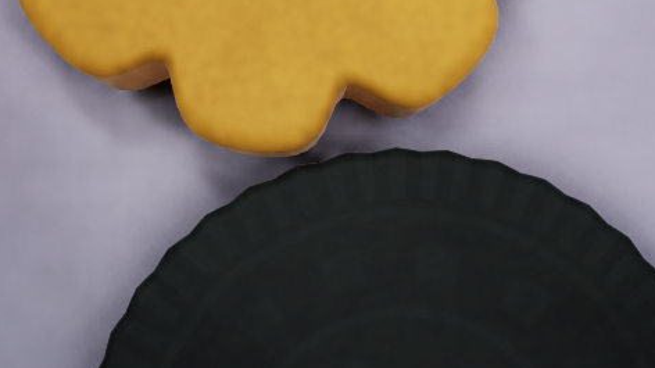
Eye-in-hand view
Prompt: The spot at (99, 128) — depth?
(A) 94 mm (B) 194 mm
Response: A

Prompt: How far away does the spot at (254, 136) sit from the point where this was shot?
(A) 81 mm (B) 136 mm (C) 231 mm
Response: A

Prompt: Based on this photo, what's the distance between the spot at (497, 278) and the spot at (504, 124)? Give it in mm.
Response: 17 mm.

